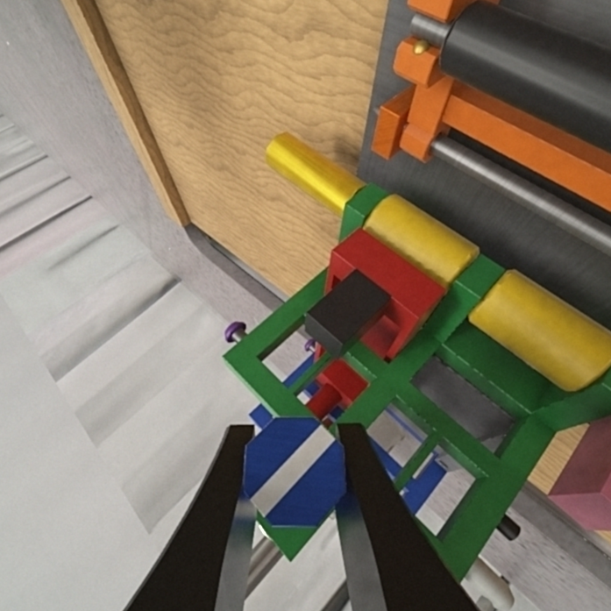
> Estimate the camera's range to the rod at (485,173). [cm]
Looks like 11.2 centimeters.
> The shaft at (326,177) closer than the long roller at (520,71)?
No
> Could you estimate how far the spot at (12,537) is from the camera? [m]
Around 0.466 meters.
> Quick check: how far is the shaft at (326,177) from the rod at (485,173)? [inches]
It's about 2.3 inches.
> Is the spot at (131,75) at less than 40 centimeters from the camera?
Yes
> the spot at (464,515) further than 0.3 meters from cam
No
